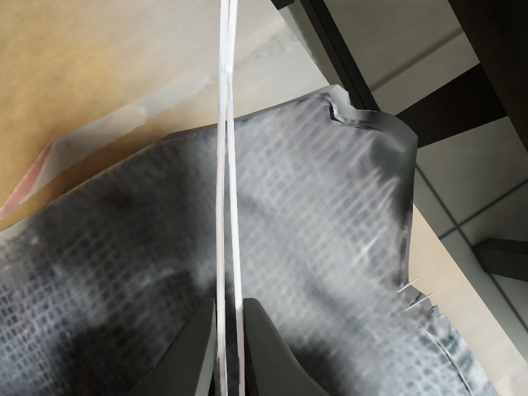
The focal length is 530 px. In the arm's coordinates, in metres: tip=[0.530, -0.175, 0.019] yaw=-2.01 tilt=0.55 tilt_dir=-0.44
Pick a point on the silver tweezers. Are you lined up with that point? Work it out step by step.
Silver tweezers: at (225, 88)
Going straight down, the gripper lands at: (230, 294)
Gap right in the picture ≈ 0.000 m
Gap up in the picture ≈ 0.052 m
Picture right, in the arm's axes = (cos(yaw), sin(yaw)) = (cos(-2.01), sin(-2.01)) = (-0.425, -0.905)
Picture up, in the arm's axes = (-sin(yaw), cos(yaw)) = (0.905, -0.425)
Move = gap right · picture right + gap up · picture up = 0.000 · (-0.425, -0.905) + 0.052 · (0.905, -0.425) = (0.047, -0.022) m
Target = tip + move = (0.530, -0.175) + (0.047, -0.022) = (0.577, -0.197) m
Length of the move = √(0.047² + (-0.022)²) = 0.052 m
Lined up (within 0.02 m)? 0.052 ≥ 0.02, so no
